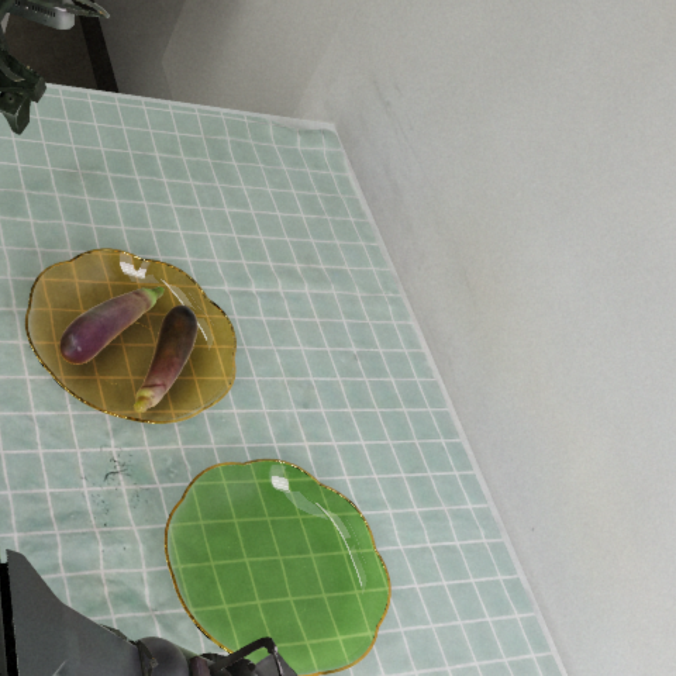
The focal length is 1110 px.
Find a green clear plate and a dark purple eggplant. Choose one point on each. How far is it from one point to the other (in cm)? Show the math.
Green clear plate: at (296, 559), depth ≈ 118.1 cm
Dark purple eggplant: at (155, 386), depth ≈ 121.0 cm
Difference across the image ≈ 23.9 cm
Depth difference = 121.0 - 118.1 = 2.9 cm
Straight-line distance = sqrt(difference across the image^2 + depth difference^2) = sqrt(23.9^2 + 2.9^2) = 24.1 cm
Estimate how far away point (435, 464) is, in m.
1.357
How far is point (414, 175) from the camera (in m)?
1.555
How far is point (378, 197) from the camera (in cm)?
163.7
